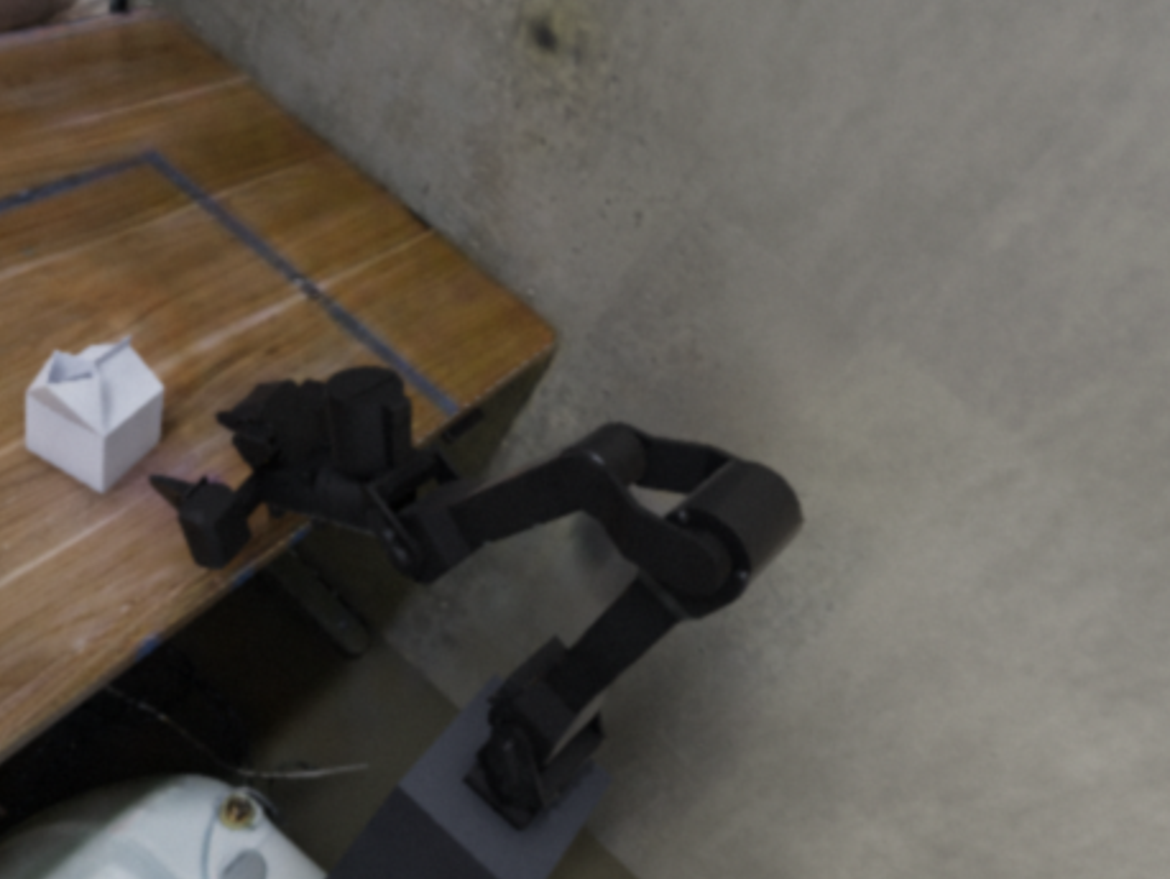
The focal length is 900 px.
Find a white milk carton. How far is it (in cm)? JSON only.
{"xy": [88, 389], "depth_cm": 70.6}
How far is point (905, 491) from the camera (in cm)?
97.0
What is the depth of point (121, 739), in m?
1.50
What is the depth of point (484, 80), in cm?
102.4
